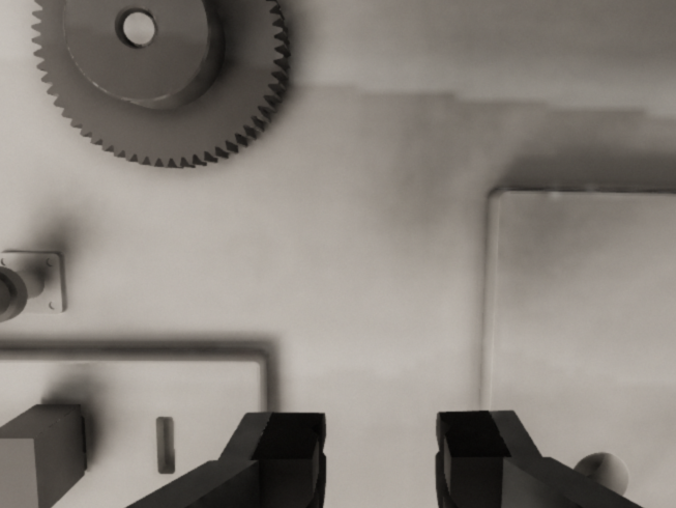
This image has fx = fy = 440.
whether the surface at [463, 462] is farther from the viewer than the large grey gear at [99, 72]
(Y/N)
N.

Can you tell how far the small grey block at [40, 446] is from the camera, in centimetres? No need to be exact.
12 centimetres.

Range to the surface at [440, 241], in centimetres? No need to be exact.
13 centimetres.

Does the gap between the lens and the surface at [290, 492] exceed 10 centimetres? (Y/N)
N.

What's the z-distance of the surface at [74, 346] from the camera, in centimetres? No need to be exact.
14 centimetres.

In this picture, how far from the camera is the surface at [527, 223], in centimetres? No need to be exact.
11 centimetres.

